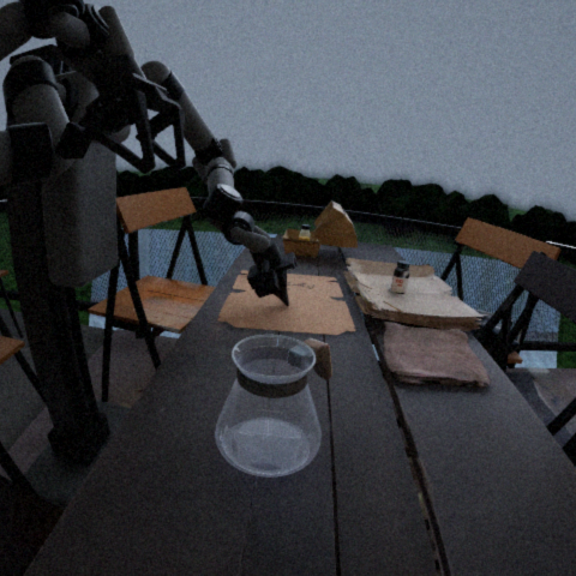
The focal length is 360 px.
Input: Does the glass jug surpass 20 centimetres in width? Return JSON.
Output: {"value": false}
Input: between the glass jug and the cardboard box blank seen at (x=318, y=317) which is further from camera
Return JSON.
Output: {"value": "cardboard box blank"}
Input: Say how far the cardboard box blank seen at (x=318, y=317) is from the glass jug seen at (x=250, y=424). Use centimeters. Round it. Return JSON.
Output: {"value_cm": 43}
